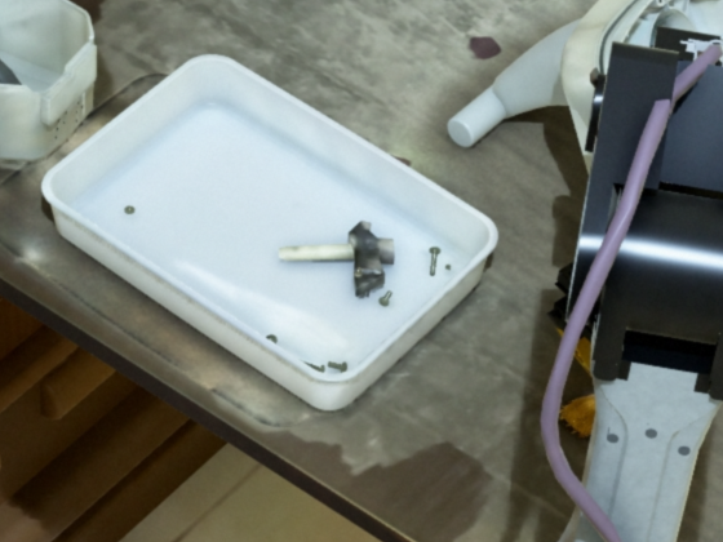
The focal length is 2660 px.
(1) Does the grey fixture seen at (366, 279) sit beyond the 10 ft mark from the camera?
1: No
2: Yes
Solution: 1
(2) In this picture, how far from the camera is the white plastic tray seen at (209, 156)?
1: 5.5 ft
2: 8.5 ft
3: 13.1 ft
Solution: 1
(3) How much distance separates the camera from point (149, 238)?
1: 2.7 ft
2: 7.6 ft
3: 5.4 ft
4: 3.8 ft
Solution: 3
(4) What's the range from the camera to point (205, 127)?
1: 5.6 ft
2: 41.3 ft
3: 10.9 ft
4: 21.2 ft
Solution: 1
